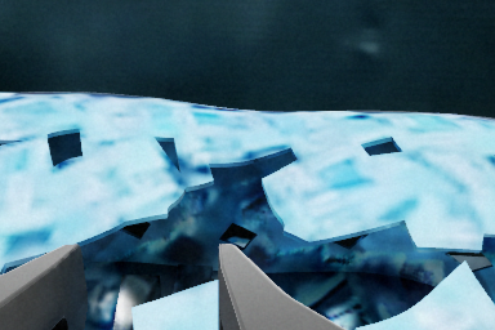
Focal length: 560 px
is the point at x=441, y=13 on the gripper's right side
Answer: yes
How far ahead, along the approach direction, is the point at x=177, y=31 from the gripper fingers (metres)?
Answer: 0.101 metres
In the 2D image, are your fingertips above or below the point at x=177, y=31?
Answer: below
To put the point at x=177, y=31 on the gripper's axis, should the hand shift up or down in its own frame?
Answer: up
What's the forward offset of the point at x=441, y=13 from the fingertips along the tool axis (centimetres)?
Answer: 9.1 centimetres
